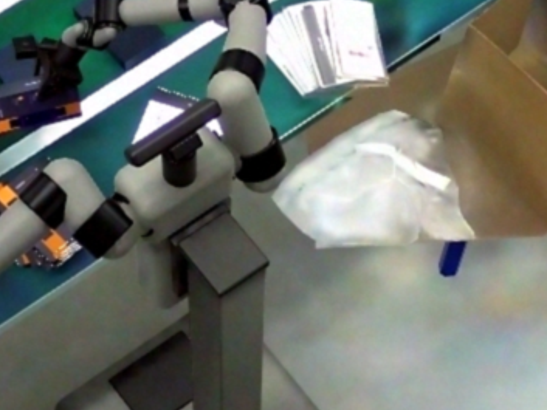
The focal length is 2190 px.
How much further from the lens than the spot at (186, 17) is the spot at (394, 172)?
2.1 feet

How far does the camera sit from the white plastic bag at (394, 203)?
15.2 feet

Is the spot at (248, 70) nearer to the point the photo was taken from than the spot at (326, 235)? True or false?
True

Is the spot at (386, 138) located more distant from the camera compared to the spot at (169, 296)? True or false?
True

What's the distance to the spot at (414, 132) from the camera position?
15.5 feet

